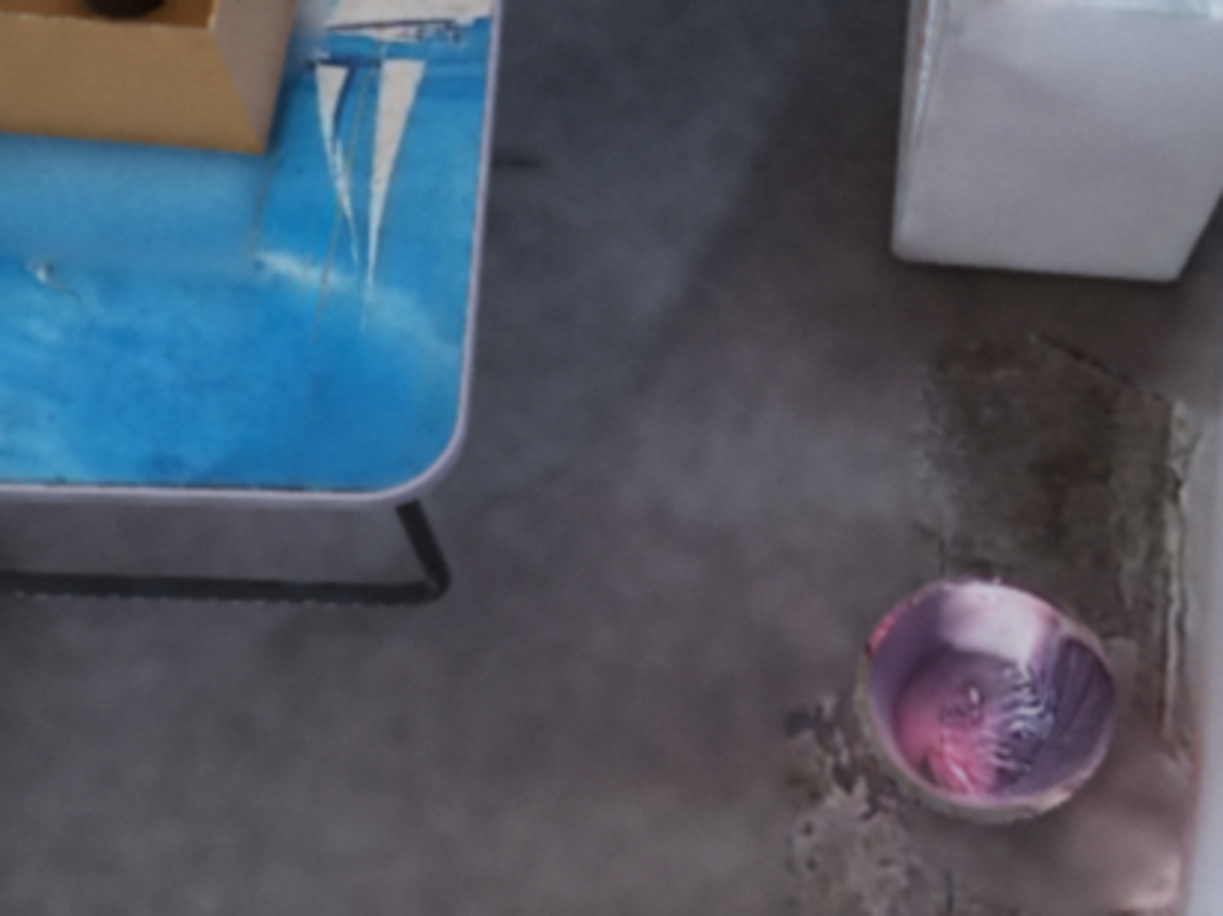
Question: how wide the purple round container seen at column 938, row 688 is? Roughly is fine.
Answer: Looks like 0.2 metres.

Question: Could you estimate how far the purple round container seen at column 938, row 688 is from the camera? Roughly is fine.
Answer: It's about 1.3 metres away.

